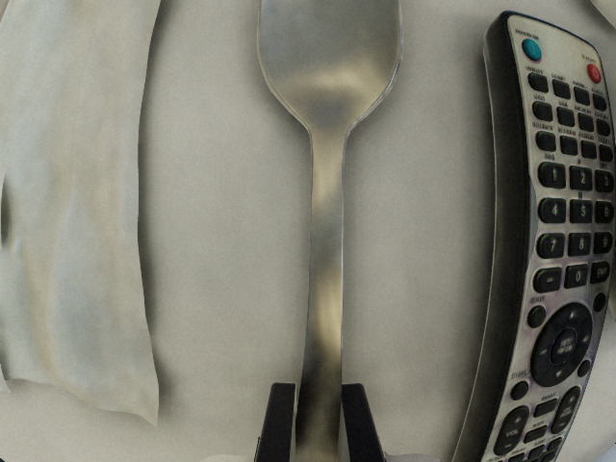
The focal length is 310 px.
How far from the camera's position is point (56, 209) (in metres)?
0.08

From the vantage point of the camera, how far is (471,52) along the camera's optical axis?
8.5 centimetres

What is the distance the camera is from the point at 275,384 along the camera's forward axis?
0.07 m

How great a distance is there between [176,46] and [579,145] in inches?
5.11

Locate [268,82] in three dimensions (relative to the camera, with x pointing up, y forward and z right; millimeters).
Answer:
(35, 68, -9)

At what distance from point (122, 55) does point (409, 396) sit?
15.2 centimetres

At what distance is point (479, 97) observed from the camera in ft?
0.28

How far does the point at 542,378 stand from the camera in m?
0.07

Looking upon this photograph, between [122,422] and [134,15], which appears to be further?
[122,422]

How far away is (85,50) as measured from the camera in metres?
0.08

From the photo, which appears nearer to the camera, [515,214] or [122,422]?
[515,214]

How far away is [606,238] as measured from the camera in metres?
0.07

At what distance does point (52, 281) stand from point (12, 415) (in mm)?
120

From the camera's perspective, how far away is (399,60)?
0.07 metres

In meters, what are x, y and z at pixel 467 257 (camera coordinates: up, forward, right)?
(-0.009, 0.092, 0.051)

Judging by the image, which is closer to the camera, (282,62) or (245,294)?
(282,62)
